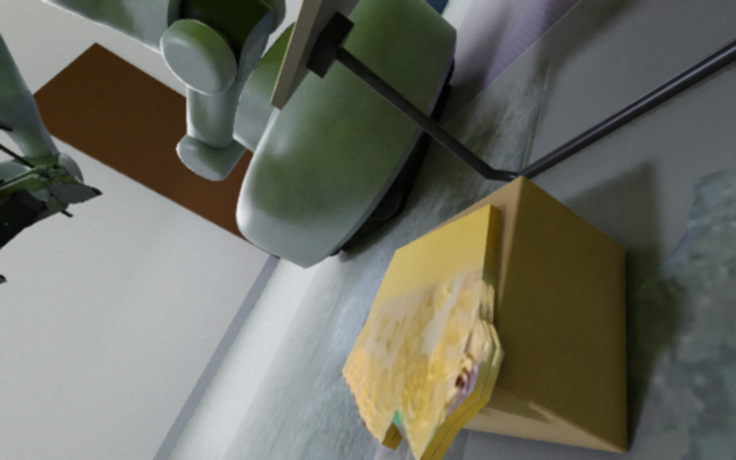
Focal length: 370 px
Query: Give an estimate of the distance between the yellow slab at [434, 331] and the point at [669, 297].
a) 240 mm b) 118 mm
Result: b
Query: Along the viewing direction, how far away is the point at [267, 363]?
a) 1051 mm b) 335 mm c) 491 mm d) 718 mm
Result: a
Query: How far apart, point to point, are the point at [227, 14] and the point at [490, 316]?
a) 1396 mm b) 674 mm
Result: b
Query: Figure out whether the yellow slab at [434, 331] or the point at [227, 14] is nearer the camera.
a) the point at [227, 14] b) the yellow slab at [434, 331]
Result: b
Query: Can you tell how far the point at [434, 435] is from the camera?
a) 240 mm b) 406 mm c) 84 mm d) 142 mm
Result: d
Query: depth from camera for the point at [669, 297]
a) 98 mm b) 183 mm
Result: b
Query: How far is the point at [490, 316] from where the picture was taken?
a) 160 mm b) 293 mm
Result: a
